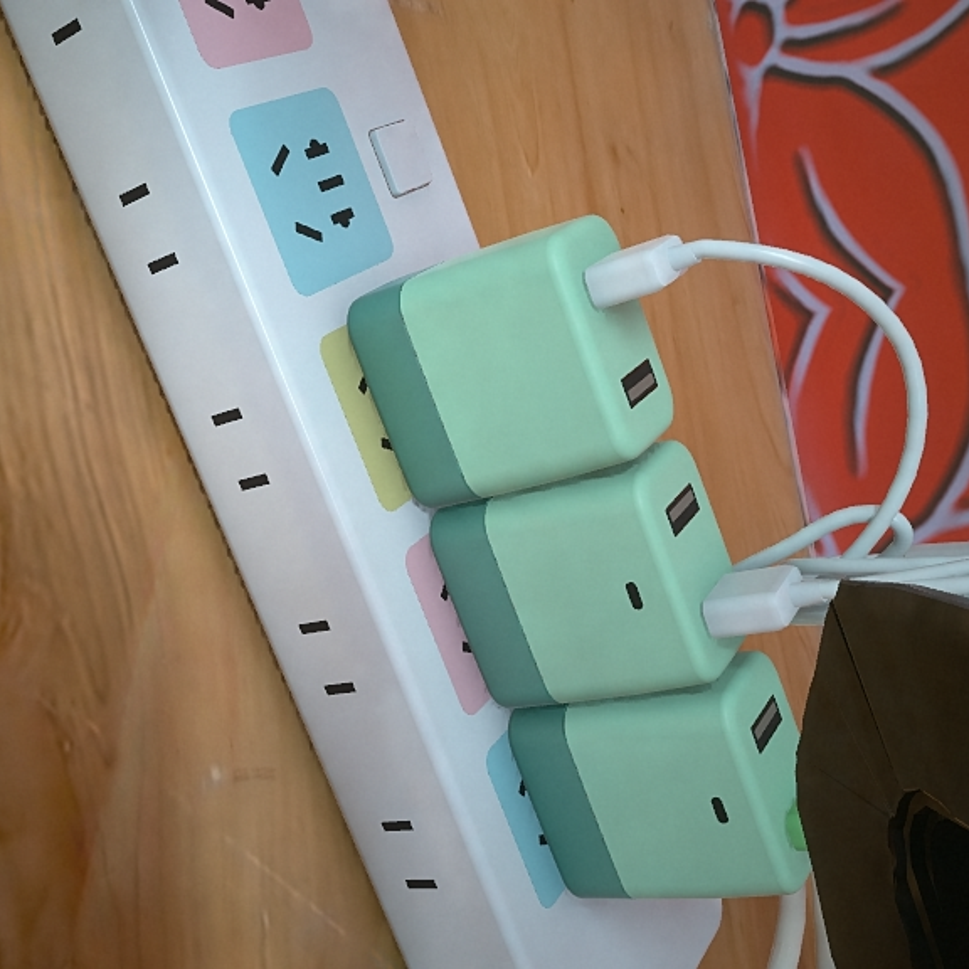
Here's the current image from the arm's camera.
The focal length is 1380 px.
Relative to the hand, does the green plug at pixel (579,349) fall on the left or right? -> right
What planar move lines the claw up with pixel (456,762), no forward motion? Round it. -> 2 centimetres to the right and 10 centimetres down
How far vertically does pixel (160,46) sit from the gripper's forward line, in the gripper's own frame? Round it. -> 2 centimetres up
Which direction and how far sideways to align the fingertips with pixel (9,762)? Round it. -> 5 centimetres to the left
Q: lateral offset of pixel (160,46) from the end effector's fingertips. Round it. -> 3 centimetres to the left
How far is pixel (9,762) displaced vertically from the end effector's aim, in the end effector frame? Round it. -> 8 centimetres down
